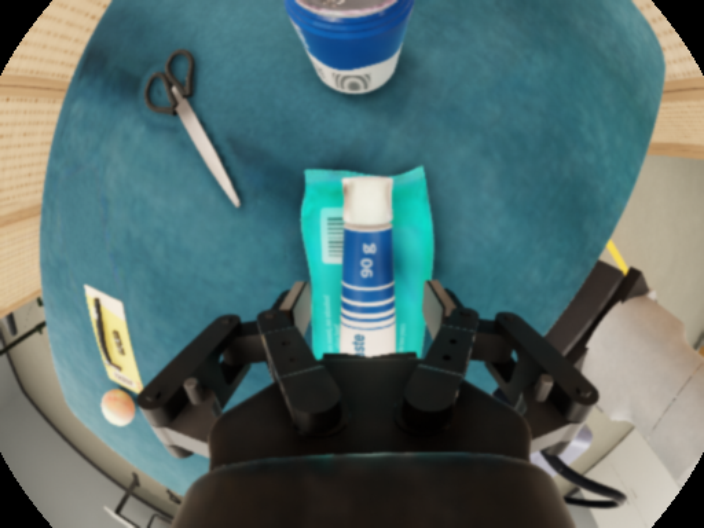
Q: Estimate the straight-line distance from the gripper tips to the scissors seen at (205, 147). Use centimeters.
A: Approx. 18.9 centimeters.
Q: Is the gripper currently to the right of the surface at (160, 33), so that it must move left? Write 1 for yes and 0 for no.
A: 1
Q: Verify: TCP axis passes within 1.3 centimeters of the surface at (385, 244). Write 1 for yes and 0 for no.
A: 0
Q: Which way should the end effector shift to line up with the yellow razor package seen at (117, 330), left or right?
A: Left.
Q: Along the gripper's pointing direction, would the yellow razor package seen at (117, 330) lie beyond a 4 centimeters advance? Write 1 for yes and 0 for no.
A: 1
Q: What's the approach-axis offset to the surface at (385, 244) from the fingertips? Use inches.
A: Approx. 0.8 inches.
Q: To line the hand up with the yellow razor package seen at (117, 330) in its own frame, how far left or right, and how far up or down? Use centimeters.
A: Left 34.0 centimeters and down 11.1 centimeters.
